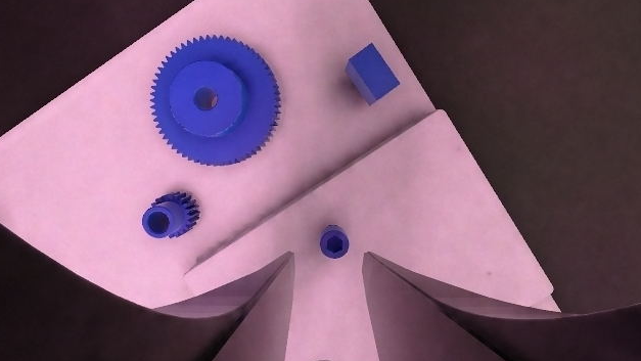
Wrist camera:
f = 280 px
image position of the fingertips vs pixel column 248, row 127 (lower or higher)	lower
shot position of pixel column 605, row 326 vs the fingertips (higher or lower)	lower
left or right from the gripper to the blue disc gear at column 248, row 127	left
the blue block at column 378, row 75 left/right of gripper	right
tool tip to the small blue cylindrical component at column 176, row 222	7 cm
